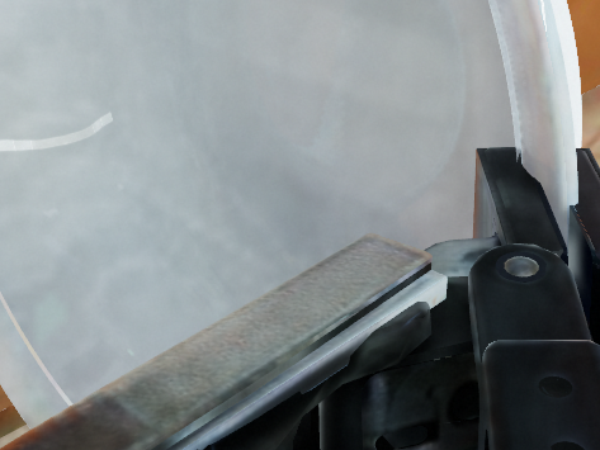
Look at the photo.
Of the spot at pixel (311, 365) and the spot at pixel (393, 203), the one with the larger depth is the spot at pixel (393, 203).
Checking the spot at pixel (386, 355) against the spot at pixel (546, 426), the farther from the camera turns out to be the spot at pixel (386, 355).
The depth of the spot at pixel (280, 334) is 10.8 cm.
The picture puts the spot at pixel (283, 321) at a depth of 11.0 cm.
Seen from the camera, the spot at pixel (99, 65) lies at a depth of 30.1 cm.
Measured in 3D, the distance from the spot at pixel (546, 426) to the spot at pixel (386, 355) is 2.5 cm.
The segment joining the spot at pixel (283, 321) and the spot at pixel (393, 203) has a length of 15.6 cm.
